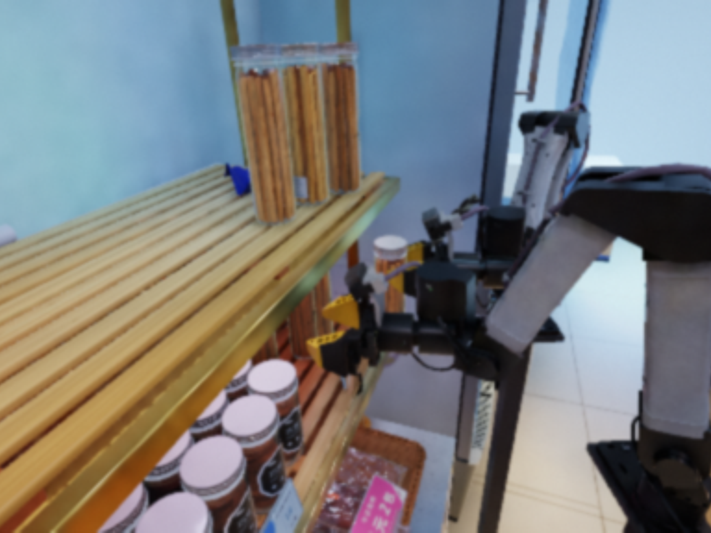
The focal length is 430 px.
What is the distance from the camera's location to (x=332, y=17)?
956 millimetres

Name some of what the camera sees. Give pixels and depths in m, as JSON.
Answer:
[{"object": "breadstick container", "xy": [254, 78], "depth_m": 0.452}]

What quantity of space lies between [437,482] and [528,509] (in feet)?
3.00

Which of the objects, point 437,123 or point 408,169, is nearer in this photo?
point 437,123

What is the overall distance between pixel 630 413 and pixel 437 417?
4.070 feet

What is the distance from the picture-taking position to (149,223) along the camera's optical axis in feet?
1.83

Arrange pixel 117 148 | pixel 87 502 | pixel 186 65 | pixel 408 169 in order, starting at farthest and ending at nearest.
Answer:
pixel 408 169, pixel 186 65, pixel 117 148, pixel 87 502

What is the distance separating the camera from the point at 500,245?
2.118 ft

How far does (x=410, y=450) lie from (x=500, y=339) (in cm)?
60.7

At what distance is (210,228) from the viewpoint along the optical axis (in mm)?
549

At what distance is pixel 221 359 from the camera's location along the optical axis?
32.6 centimetres

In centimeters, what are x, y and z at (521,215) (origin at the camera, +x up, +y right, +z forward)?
(7.5, 24.2, 63.6)

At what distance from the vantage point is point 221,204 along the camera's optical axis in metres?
0.62

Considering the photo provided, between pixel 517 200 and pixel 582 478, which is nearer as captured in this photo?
pixel 517 200

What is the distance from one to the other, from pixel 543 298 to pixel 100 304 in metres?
0.44

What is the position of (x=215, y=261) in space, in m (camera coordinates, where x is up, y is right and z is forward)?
(0.005, -0.150, 0.447)

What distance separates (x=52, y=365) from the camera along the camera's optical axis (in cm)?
29.6

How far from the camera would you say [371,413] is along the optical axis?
148.8 cm
